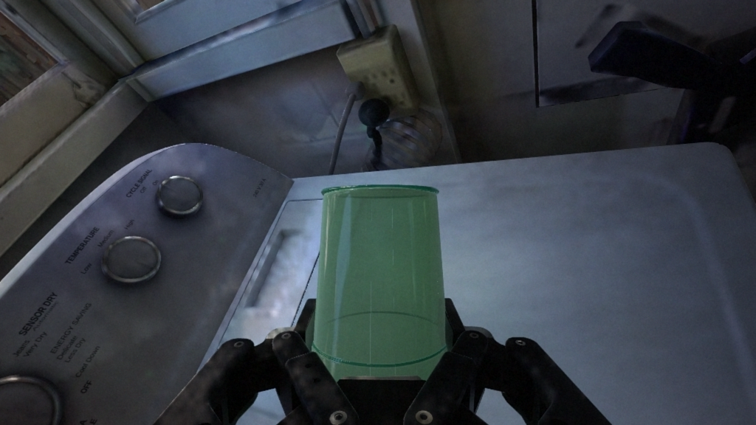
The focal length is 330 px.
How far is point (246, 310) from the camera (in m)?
0.398
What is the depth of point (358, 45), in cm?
41.9
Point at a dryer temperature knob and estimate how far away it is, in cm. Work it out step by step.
Pixel: (135, 266)
Edges: (131, 236), (131, 285)
Size in the image = 285 - 236 = 49 px
Actual size ≈ 5.2 cm
Depth = focal length * actual size / size in the image = 330 * 5.2 / 49 = 35.0 cm
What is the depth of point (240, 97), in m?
0.603
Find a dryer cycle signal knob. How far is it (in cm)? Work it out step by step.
Pixel: (180, 201)
Edges: (178, 176), (178, 219)
Size in the image = 219 - 176 = 43 px
Actual size ≈ 5.1 cm
Depth = focal length * actual size / size in the image = 330 * 5.1 / 43 = 39.1 cm
